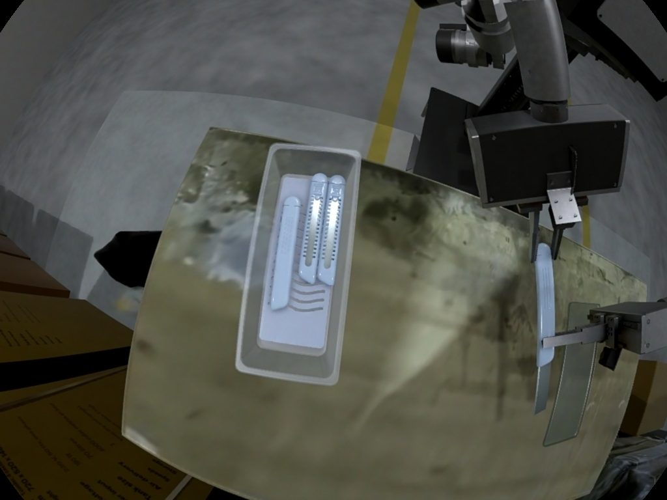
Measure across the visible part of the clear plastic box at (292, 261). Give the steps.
True size ≈ 12.0 cm
Endpoints: (247, 257), (351, 268)
Apparent size = √((351 − 247)² + (268 − 257)²) = 105 px
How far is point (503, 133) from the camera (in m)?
0.176
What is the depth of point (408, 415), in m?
0.335
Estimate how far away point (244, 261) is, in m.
0.372
